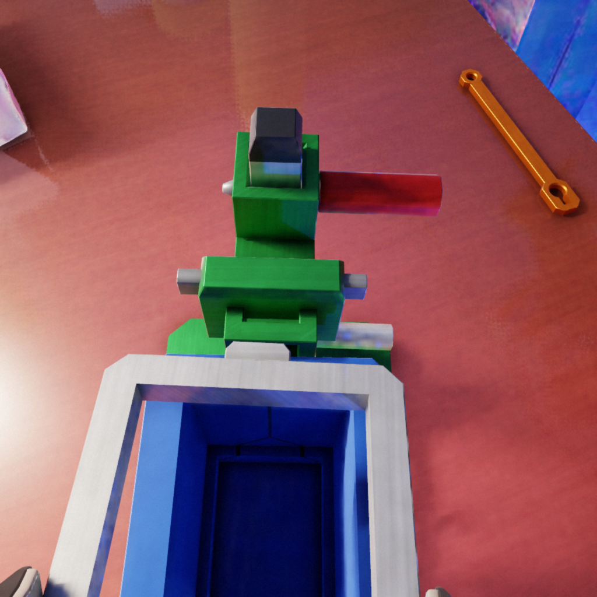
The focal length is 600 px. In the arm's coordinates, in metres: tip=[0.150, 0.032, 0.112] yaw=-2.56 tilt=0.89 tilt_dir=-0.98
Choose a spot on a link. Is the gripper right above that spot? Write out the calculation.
Link: pixel (501, 122)
Spot straight below the gripper: below the picture
Offset right in the picture ≈ 0.133 m
Offset up in the picture ≈ 0.288 m
Picture right, in the arm's axes = (cos(yaw), sin(yaw)) = (cos(-2.56), sin(-2.56)) = (-0.836, -0.549)
Picture up, in the arm's axes = (-sin(yaw), cos(yaw)) = (0.549, -0.836)
Move = offset right × picture right + offset up × picture up = 0.133 × (-0.836, -0.549) + 0.288 × (0.549, -0.836) = (0.047, -0.314) m
Target = tip + move = (0.150, 0.032) + (0.047, -0.314) = (0.197, -0.282) m
Distance to move = √(0.047² + (-0.314)²) = 0.317 m
Lined up (within 0.02 m)? 0.317 ≥ 0.02, so no
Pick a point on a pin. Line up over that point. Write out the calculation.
Pin: pixel (344, 189)
Spot straight below the gripper: below the picture
Offset right in the picture ≈ 0.020 m
Offset up in the picture ≈ 0.109 m
Picture right, in the arm's axes = (cos(yaw), sin(yaw)) = (cos(-2.56), sin(-2.56)) = (-0.836, -0.549)
Picture up, in the arm's axes = (-sin(yaw), cos(yaw)) = (0.549, -0.836)
Move = offset right × picture right + offset up × picture up = 0.020 × (-0.836, -0.549) + 0.109 × (0.549, -0.836) = (0.043, -0.102) m
Target = tip + move = (0.150, 0.032) + (0.043, -0.102) = (0.193, -0.070) m
Distance to move = √(0.043² + (-0.102)²) = 0.111 m
Lined up before moving (within 0.02 m)? 0.111 ≥ 0.02, so no
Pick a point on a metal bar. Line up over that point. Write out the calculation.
Metal bar: pixel (279, 140)
Spot straight below the gripper: below the picture
Offset right in the picture ≈ 0.001 m
Offset up in the picture ≈ 0.106 m
Picture right, in the arm's axes = (cos(yaw), sin(yaw)) = (cos(-2.56), sin(-2.56)) = (-0.836, -0.549)
Picture up, in the arm's axes = (-sin(yaw), cos(yaw)) = (0.549, -0.836)
Move = offset right × picture right + offset up × picture up = 0.001 × (-0.836, -0.549) + 0.106 × (0.549, -0.836) = (0.057, -0.089) m
Target = tip + move = (0.150, 0.032) + (0.057, -0.089) = (0.207, -0.057) m
Distance to move = √(0.057² + (-0.089)²) = 0.106 m
Lined up before moving (within 0.02 m)? 0.106 ≥ 0.02, so no
